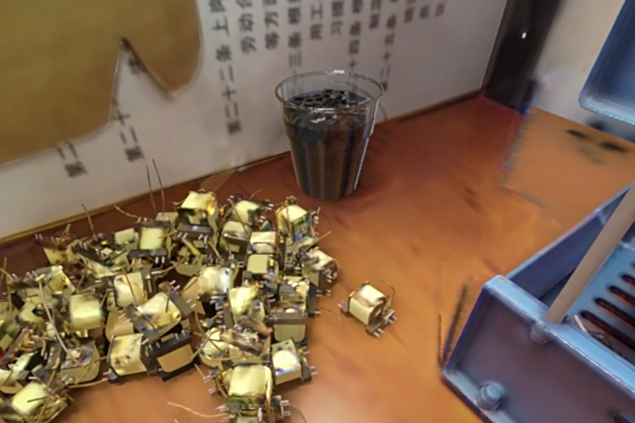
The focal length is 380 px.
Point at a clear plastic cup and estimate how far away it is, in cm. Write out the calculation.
Position in the image: (316, 152)
Edge pixels: (323, 70), (353, 189)
Span in the image = √((353 − 323)² + (189 − 70)²) = 123 px
True span ≈ 7.8 cm
Distance from the camera = focal length × true span / span in the image = 380 × 7.8 / 123 = 24.1 cm
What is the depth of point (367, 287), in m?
0.178
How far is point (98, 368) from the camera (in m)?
0.163
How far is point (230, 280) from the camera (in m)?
0.170
